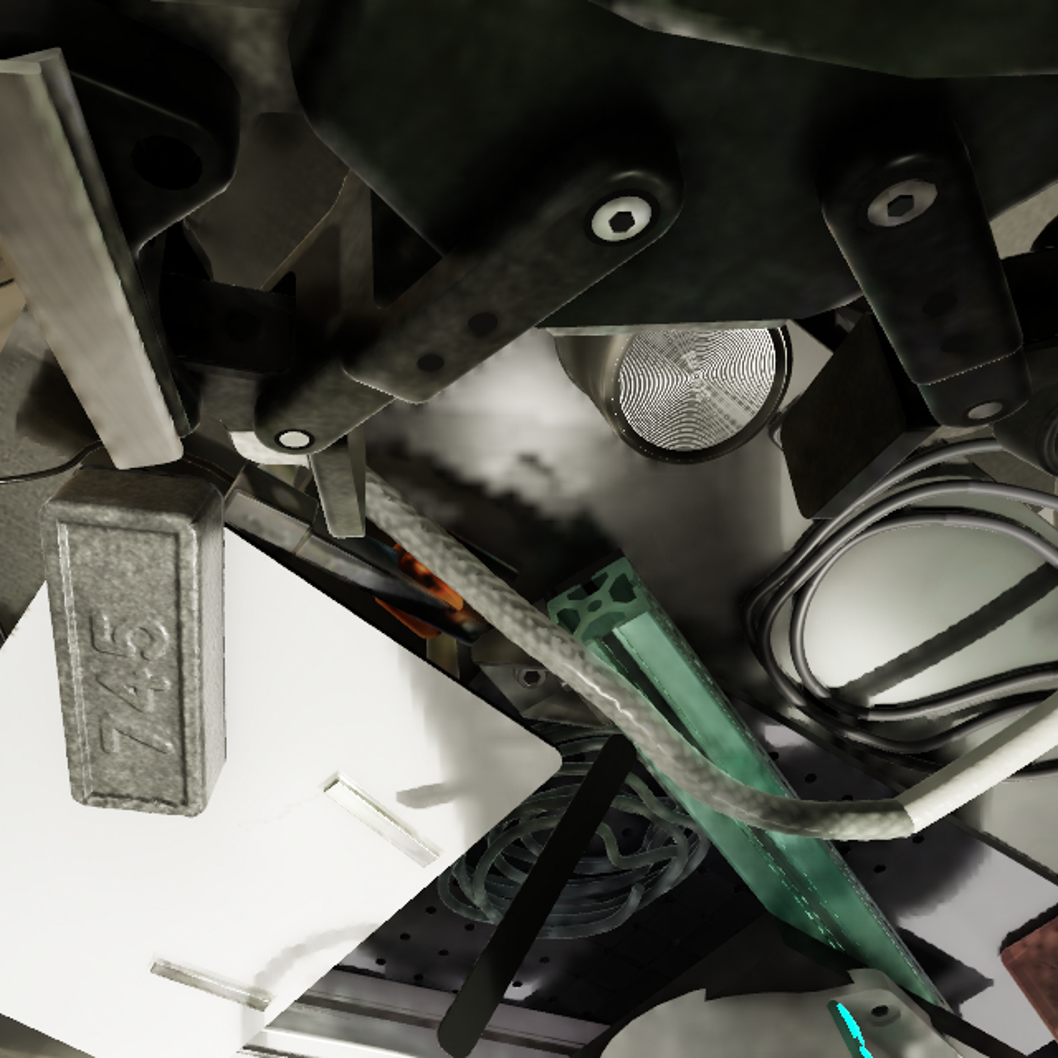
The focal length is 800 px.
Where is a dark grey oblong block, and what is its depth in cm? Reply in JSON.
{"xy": [118, 549], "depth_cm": 25.0}
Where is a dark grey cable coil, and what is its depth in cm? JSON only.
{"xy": [820, 554], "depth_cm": 33.0}
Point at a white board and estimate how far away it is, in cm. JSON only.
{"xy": [313, 744], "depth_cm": 31.5}
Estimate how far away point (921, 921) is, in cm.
43.4
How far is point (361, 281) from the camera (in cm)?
9.7
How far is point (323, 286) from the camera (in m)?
0.105
